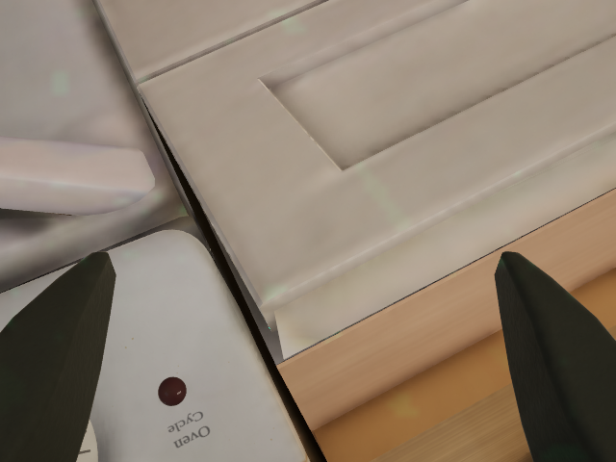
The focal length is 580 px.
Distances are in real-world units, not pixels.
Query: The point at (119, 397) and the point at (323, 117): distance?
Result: roughly 13.4 cm
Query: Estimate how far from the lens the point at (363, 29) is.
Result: 26.2 cm or so.
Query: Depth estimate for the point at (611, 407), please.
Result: It's about 9.0 cm away.
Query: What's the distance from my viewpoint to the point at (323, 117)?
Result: Around 24.4 cm.
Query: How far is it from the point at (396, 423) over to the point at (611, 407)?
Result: Close to 16.5 cm.
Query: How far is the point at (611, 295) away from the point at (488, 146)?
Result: About 10.7 cm.
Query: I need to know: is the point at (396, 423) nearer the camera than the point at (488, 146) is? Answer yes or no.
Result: no
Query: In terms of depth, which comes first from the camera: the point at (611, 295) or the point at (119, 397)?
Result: The point at (119, 397), by the look of it.
